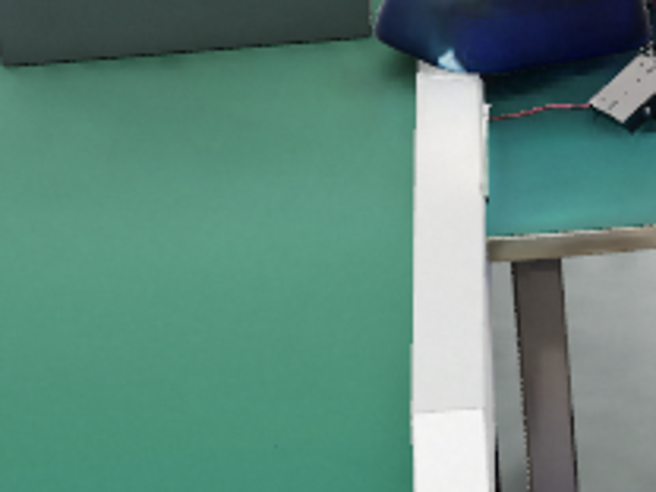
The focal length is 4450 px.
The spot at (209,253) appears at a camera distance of 3.53 meters.
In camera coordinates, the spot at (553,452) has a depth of 3.60 meters.
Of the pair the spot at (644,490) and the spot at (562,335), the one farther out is the spot at (644,490).
